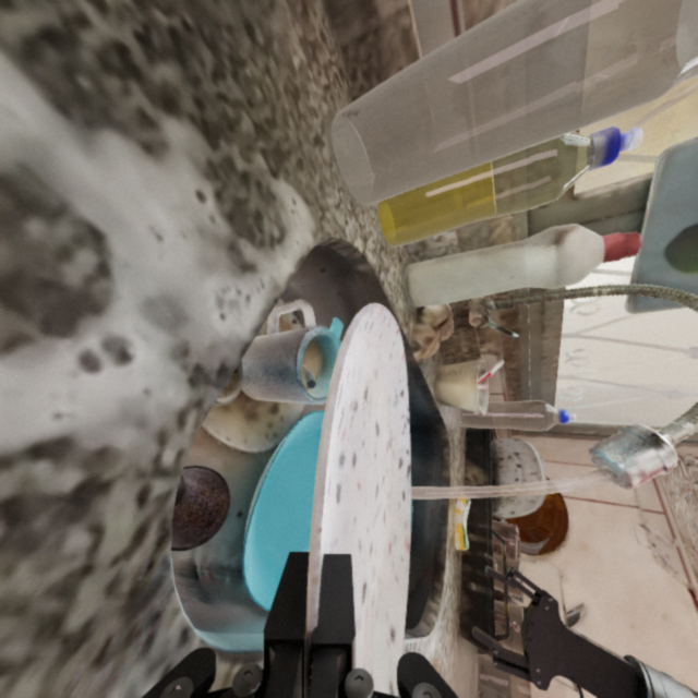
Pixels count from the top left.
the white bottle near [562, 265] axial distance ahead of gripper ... 23.0 cm
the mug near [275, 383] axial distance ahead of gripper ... 20.3 cm
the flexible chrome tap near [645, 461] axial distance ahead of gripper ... 15.9 cm
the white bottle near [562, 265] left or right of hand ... right
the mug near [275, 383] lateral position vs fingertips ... 6.6 cm left
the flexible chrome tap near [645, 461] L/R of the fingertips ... right
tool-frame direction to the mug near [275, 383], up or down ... up
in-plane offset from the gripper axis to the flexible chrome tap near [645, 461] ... 25.5 cm right; 3.4 cm down
